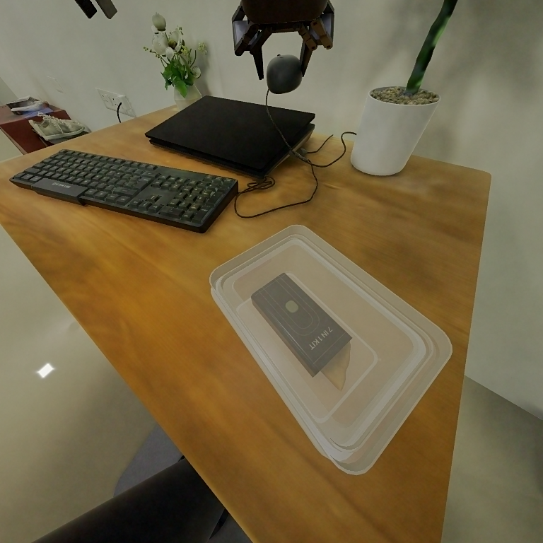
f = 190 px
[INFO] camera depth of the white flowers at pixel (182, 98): 0.588 meters
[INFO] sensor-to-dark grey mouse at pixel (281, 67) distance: 0.282 meters
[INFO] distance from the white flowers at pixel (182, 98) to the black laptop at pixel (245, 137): 0.382 meters
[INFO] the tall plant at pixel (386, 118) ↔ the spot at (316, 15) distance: 0.169 meters
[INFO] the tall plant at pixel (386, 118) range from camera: 0.298 meters
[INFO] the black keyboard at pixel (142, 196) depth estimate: 0.320 meters
